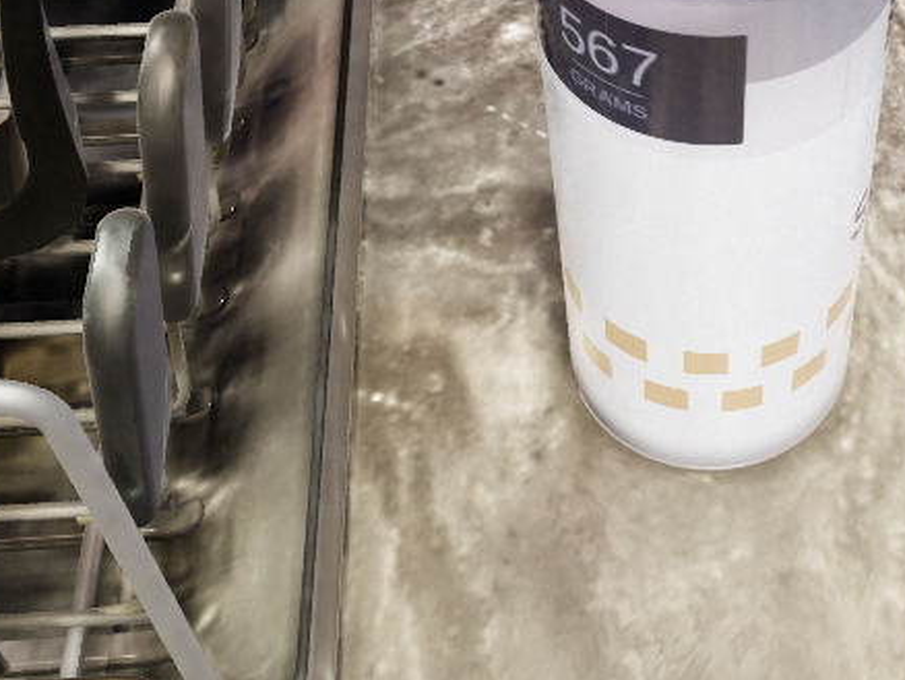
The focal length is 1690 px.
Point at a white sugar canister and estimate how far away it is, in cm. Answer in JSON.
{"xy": [676, 143], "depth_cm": 32.8}
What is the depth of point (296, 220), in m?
0.441
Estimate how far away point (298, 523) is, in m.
0.380
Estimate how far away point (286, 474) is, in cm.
39.1
